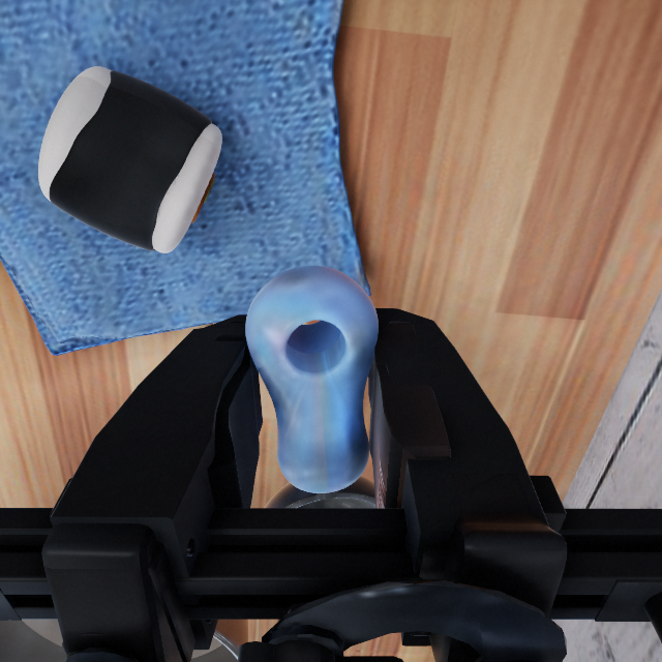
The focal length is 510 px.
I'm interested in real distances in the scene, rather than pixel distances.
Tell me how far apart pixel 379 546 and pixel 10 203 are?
0.134 m

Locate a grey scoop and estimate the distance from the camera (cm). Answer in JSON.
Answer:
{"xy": [328, 387], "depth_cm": 8.7}

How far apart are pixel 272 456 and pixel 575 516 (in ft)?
0.466

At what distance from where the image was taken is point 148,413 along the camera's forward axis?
0.070 meters

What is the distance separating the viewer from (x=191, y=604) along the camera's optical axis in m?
0.066

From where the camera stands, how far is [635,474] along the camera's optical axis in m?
0.168

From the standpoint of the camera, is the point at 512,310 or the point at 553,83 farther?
the point at 512,310

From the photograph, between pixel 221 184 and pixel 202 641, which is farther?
pixel 221 184

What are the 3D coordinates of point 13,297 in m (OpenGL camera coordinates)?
(-0.101, 0.011, -0.163)

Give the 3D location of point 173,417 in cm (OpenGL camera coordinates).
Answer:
(-2.1, -1.2, -7.0)

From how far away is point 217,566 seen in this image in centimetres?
6.3

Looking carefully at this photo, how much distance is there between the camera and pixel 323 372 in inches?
3.35

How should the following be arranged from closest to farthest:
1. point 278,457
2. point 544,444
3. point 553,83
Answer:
1. point 278,457
2. point 553,83
3. point 544,444

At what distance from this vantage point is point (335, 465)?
0.096m

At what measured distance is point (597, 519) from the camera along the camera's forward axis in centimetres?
6.9

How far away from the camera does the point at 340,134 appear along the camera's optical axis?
5.50 inches

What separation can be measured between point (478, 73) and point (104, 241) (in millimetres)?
112

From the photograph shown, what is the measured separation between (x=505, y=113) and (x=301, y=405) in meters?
0.100
